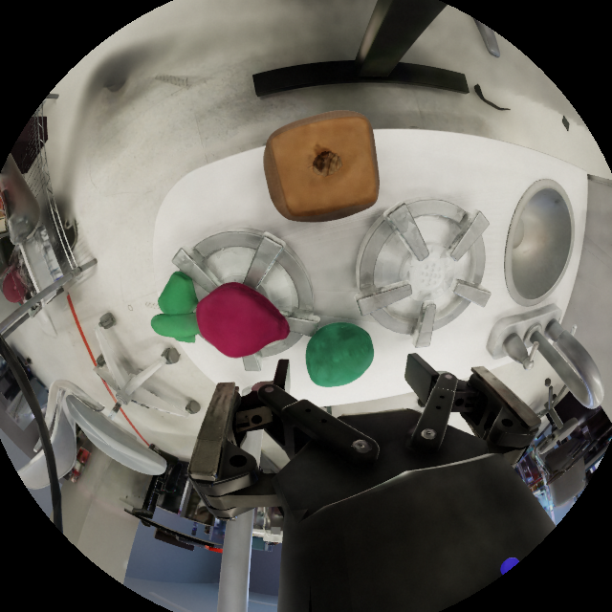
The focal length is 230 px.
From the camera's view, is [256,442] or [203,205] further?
[256,442]

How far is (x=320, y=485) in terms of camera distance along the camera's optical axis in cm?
5.5

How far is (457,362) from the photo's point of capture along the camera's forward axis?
0.25 meters

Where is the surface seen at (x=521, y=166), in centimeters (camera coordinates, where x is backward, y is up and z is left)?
(-12.6, 14.0, -21.6)

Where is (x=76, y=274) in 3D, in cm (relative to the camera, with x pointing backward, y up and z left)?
(-53.4, 11.4, 84.2)

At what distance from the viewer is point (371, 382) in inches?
10.41

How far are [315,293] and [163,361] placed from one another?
0.83 metres

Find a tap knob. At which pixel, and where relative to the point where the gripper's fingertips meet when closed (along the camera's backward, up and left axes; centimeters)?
(518, 355), offset (-1.8, -1.7, -22.3)

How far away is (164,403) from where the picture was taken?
896 mm

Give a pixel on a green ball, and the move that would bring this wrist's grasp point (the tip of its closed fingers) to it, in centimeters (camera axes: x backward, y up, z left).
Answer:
(326, 366), offset (-0.3, -0.5, 1.5)

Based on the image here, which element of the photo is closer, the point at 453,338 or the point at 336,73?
the point at 453,338

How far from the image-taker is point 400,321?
205mm

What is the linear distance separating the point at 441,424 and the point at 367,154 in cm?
13.4

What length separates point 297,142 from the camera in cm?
10.2

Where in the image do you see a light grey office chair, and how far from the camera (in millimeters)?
(111, 438), 468 millimeters

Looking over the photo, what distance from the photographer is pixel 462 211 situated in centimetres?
15.0

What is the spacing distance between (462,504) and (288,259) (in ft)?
0.58

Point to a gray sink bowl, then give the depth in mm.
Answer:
[528, 271], 218 mm

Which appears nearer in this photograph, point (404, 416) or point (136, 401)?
point (404, 416)

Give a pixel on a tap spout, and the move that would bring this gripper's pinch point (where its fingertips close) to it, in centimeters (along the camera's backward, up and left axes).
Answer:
(549, 352), offset (0.2, -1.6, -27.2)

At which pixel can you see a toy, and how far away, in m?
(250, 313), 0.153 m

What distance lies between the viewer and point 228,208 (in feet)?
0.55
